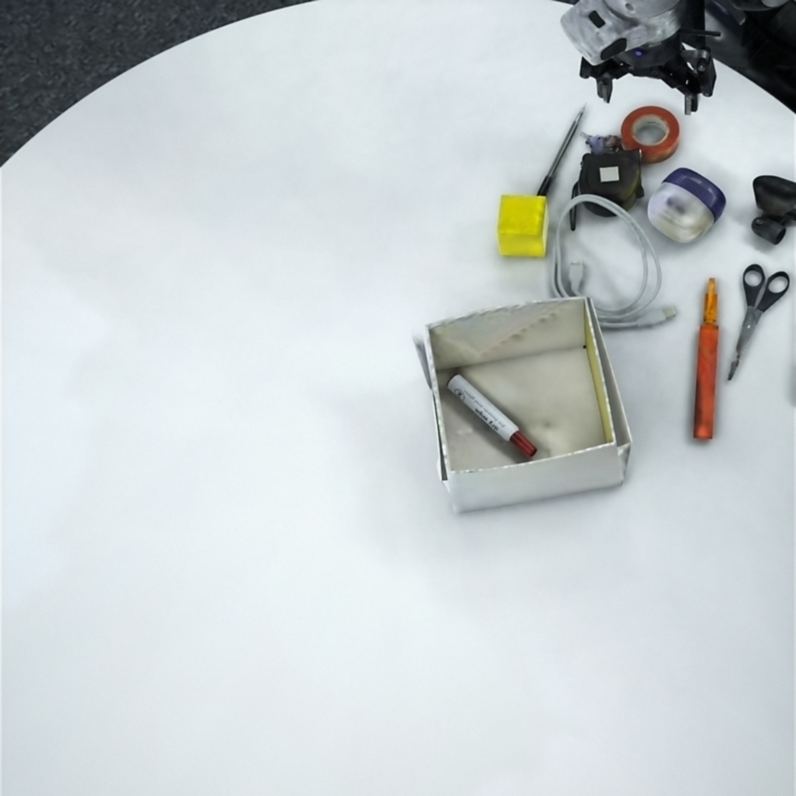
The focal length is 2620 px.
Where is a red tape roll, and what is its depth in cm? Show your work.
Position in the image: (635, 119)
Opposite edges: (650, 105), (650, 164)
Size in the image = 164 - 105 = 59 px
Actual size ≈ 6.9 cm
Depth = focal length · actual size / size in the image = 2620 · 6.9 / 59 = 306.4 cm
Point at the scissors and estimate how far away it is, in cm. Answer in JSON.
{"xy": [766, 298], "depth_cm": 284.0}
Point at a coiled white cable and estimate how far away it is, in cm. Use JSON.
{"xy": [599, 201], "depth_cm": 287.0}
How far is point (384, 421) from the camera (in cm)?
282.7
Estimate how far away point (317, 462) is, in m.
2.813
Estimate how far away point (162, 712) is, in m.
2.697
